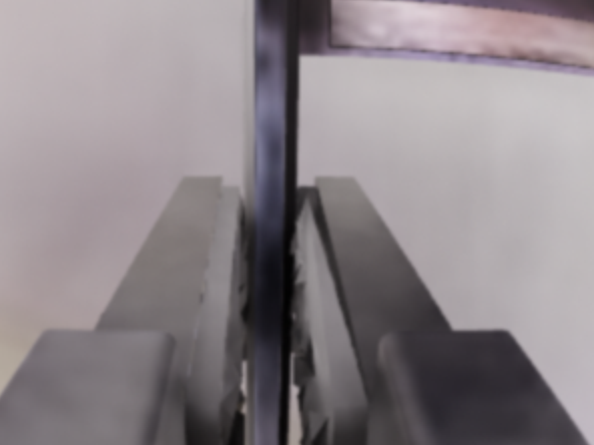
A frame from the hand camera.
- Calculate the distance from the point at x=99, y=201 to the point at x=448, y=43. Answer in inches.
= 4.3
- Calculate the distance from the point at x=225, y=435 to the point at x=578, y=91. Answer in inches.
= 5.5
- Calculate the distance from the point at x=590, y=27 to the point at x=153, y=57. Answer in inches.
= 3.9
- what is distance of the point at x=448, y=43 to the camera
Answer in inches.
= 2.4
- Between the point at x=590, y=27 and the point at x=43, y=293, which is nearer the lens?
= point at x=590, y=27
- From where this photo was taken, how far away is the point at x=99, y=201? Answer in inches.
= 5.9
